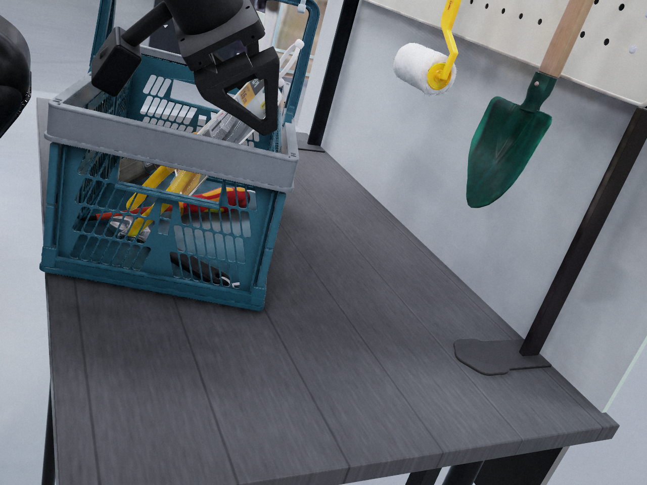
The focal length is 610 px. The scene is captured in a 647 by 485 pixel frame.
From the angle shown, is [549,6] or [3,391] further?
[3,391]

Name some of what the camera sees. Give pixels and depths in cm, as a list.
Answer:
- green trowel (498, 135): 50.8 cm
- teal basket (68, 244): 52.2 cm
- paint roller (434, 78): 60.7 cm

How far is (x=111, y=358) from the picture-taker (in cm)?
45.4

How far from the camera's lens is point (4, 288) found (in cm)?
188.2

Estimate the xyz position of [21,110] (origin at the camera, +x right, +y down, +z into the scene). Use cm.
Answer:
(-26.5, -11.6, 53.3)

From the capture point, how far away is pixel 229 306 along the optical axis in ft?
1.824

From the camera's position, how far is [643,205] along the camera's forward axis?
20.81 inches

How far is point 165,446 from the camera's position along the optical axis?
393mm

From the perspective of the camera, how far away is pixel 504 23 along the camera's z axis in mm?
641

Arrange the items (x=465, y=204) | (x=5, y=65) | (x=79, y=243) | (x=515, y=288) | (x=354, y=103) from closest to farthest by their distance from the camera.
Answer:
(x=5, y=65) < (x=79, y=243) < (x=515, y=288) < (x=465, y=204) < (x=354, y=103)

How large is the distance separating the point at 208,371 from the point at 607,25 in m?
0.447

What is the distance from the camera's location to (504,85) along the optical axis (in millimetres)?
683

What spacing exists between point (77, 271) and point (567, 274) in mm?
443

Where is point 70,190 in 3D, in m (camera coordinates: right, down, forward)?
(-0.209, -0.043, 0.500)

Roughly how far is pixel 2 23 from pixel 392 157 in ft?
1.694

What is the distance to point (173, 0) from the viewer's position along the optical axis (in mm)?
457

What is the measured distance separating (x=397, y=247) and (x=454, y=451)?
0.346 m

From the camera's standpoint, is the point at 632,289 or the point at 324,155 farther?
the point at 324,155
